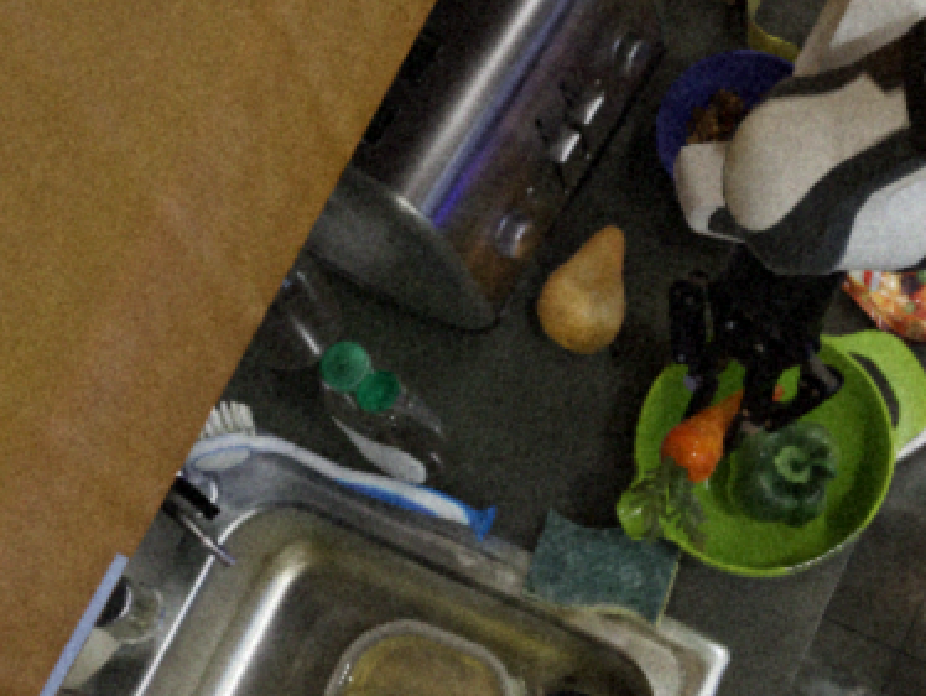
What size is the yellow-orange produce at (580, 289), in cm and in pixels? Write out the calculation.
True span ≈ 8.2 cm
Edge pixels: (580, 247), (580, 354)
Span in the image = 354 - 247 = 107 px
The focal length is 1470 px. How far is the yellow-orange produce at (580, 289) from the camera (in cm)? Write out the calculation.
Distance = focal length · true span / span in the image = 1470 · 8.2 / 107 = 112.7 cm
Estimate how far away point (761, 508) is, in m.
1.07
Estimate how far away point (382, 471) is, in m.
1.16
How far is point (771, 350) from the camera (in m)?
0.97
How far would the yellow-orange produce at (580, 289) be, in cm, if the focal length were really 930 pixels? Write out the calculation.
Distance = focal length · true span / span in the image = 930 · 8.2 / 107 = 71.3 cm
